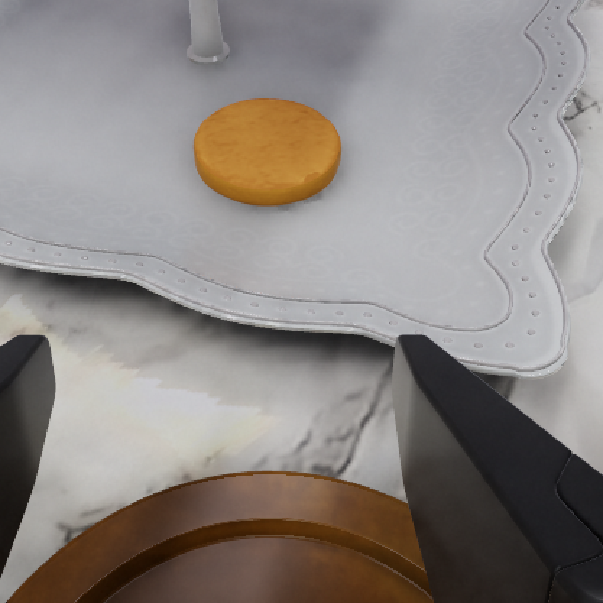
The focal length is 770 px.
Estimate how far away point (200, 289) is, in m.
0.17
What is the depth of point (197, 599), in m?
0.14
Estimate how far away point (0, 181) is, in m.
0.22
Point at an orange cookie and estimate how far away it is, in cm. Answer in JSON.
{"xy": [285, 154], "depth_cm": 21.7}
